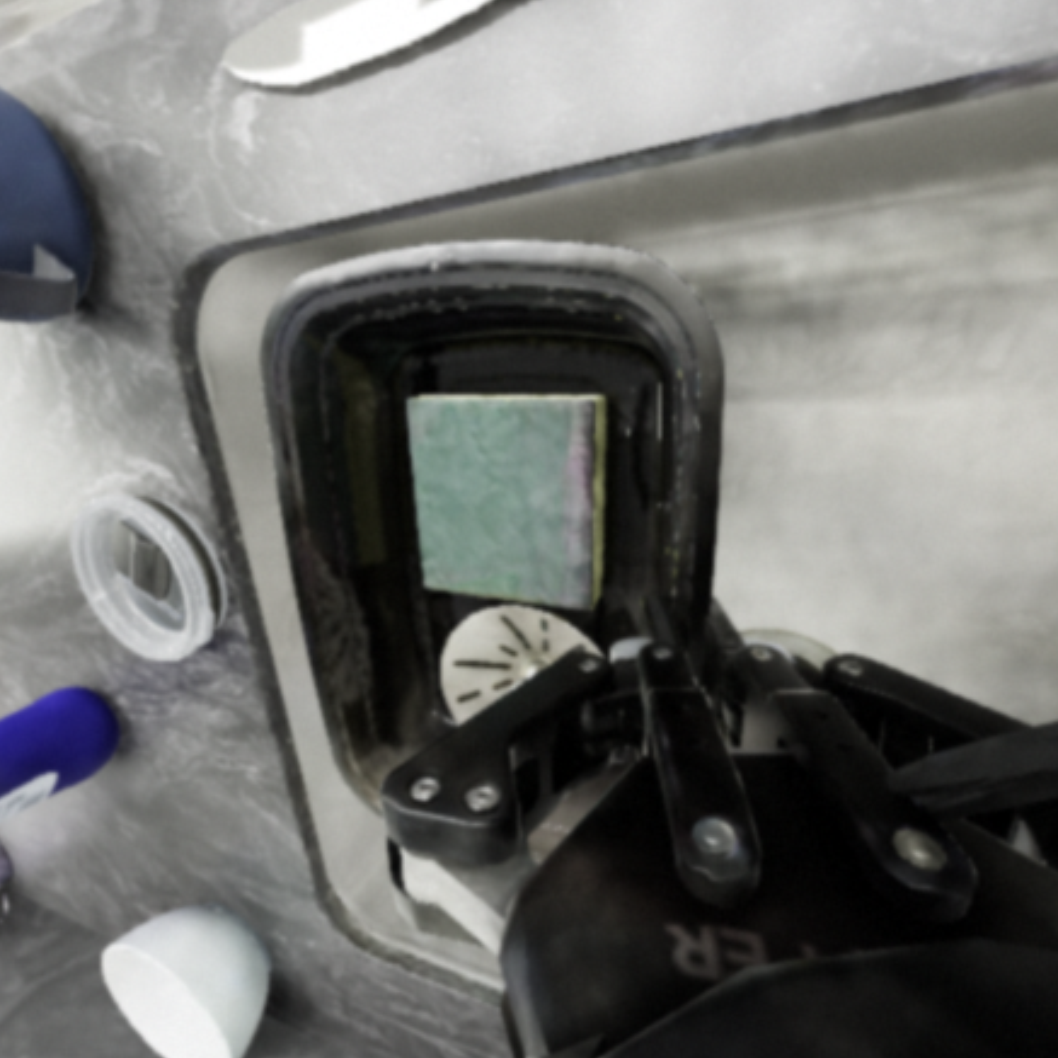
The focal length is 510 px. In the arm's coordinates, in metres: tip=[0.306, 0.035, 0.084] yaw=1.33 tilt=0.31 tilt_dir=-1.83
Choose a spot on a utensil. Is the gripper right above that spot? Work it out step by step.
Utensil: pixel (335, 23)
Spot straight below the gripper: (713, 515)
Offset right in the image ≈ -0.115 m
Offset up in the image ≈ 0.184 m
Image right, in the arm's axes = (cos(yaw), sin(yaw)) = (cos(1.33), sin(1.33)) = (0.238, 0.971)
Image up, in the arm's axes = (-sin(yaw), cos(yaw)) = (-0.971, 0.238)
Move = offset right * image right + offset up * image up = -0.115 * (0.238, 0.971) + 0.184 * (-0.971, 0.238) = (-0.206, -0.068) m
Goal = tip + move = (0.306, 0.035) + (-0.206, -0.068) = (0.100, -0.033) m
Length of the move = sqrt((-0.206)^2 + (-0.068)^2) = 0.217 m
Lined up (within 0.02 m)? 0.217 >= 0.02, so no
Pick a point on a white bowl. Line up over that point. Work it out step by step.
White bowl: pixel (207, 989)
Spot straight below the gripper: (713, 515)
Offset right in the image ≈ -0.266 m
Offset up in the image ≈ -0.272 m
Image right, in the arm's axes = (cos(yaw), sin(yaw)) = (cos(1.33), sin(1.33)) = (0.238, 0.971)
Image up, in the arm's axes = (-sin(yaw), cos(yaw)) = (-0.971, 0.238)
Move = offset right * image right + offset up * image up = -0.266 * (0.238, 0.971) + (-0.272) * (-0.971, 0.238) = (0.201, -0.323) m
Goal = tip + move = (0.306, 0.035) + (0.201, -0.323) = (0.507, -0.288) m
Length of the move = sqrt(0.201^2 + (-0.323)^2) = 0.380 m
Lined up before the move (within 0.02 m)? 0.380 >= 0.02, so no
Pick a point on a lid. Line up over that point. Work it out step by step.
Lid: pixel (168, 596)
Spot straight below the gripper: (713, 515)
Offset right in the image ≈ -0.267 m
Offset up in the image ≈ -0.027 m
Image right, in the arm's axes = (cos(yaw), sin(yaw)) = (cos(1.33), sin(1.33)) = (0.238, 0.971)
Image up, in the arm's axes = (-sin(yaw), cos(yaw)) = (-0.971, 0.238)
Move = offset right * image right + offset up * image up = -0.267 * (0.238, 0.971) + (-0.027) * (-0.971, 0.238) = (-0.037, -0.266) m
Goal = tip + move = (0.306, 0.035) + (-0.037, -0.266) = (0.269, -0.231) m
Length of the move = sqrt((-0.037)^2 + (-0.266)^2) = 0.269 m
Lined up before the move (within 0.02 m)? 0.269 >= 0.02, so no
